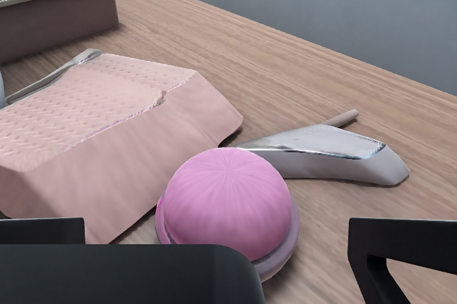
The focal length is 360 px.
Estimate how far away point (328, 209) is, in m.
0.195
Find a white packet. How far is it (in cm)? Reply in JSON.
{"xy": [321, 143], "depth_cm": 21.2}
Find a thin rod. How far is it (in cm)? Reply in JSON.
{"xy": [337, 121], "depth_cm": 24.8}
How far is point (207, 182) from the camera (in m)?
0.151
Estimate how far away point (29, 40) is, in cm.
33.5
